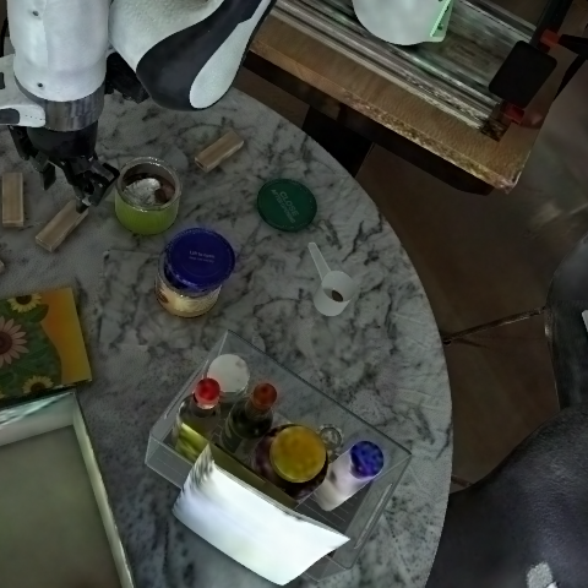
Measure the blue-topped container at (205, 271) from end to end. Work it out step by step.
Actual span ≈ 8.6 cm
Edge pixels: (166, 258), (235, 258)
Span in pixels = 235 − 166 = 69 px
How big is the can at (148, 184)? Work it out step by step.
Actual span ≈ 10.5 cm
Edge pixels: (140, 235), (153, 157)
Span in pixels = √((153 − 140)² + (235 − 157)²) = 79 px
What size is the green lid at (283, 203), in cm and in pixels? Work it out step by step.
Actual span ≈ 8.8 cm
Edge pixels: (257, 195), (315, 214)
Span in pixels = √((315 − 257)² + (214 − 195)²) = 61 px
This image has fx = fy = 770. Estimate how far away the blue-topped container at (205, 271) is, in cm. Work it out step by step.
Depth = focal length × actual span / span in pixels = 770 × 8.6 / 69 = 96.0 cm
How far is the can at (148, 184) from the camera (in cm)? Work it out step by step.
Depth = focal length × actual span / span in pixels = 770 × 10.5 / 79 = 102.3 cm
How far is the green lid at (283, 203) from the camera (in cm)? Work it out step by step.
Depth = focal length × actual span / span in pixels = 770 × 8.8 / 61 = 111.1 cm
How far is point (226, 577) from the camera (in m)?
0.868
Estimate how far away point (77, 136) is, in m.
0.808
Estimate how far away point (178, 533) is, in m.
0.878
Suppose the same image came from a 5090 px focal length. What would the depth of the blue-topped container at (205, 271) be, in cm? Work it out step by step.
Depth = focal length × actual span / span in pixels = 5090 × 8.6 / 69 = 634.4 cm
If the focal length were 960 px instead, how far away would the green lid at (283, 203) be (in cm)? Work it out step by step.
Depth = focal length × actual span / span in pixels = 960 × 8.8 / 61 = 138.5 cm
